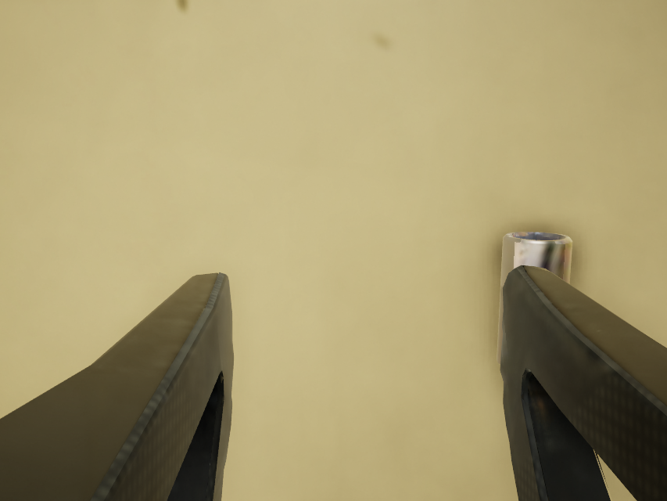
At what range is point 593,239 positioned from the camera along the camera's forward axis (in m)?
0.150

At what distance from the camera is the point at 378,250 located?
0.157 meters

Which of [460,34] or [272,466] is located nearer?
[460,34]

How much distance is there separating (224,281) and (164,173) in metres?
0.066

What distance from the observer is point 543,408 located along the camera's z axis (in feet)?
0.328

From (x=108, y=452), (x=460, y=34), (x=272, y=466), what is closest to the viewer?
(x=108, y=452)

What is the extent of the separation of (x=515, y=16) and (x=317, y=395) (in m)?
0.085

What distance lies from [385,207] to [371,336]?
0.027 meters

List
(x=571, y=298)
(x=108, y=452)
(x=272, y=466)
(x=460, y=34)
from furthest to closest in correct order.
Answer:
(x=272, y=466) > (x=460, y=34) > (x=571, y=298) > (x=108, y=452)

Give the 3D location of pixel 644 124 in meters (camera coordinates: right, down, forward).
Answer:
(0.057, -0.023, 0.145)

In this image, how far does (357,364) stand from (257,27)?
0.071 m

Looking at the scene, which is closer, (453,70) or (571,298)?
(571,298)

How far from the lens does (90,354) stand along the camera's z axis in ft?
0.560

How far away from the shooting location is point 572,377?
0.270 feet

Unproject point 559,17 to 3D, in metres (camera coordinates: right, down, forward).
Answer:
(0.041, -0.043, 0.145)

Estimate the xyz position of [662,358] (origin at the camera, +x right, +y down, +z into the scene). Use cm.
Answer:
(3.2, 1.0, 7.6)

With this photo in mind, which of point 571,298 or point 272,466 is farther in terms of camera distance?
point 272,466

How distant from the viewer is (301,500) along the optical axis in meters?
0.169

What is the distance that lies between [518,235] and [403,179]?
24mm

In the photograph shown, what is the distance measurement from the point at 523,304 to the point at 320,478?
3.29 inches

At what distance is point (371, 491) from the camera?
0.166m

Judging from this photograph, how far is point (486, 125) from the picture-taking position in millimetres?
150

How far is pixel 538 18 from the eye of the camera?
14.5cm
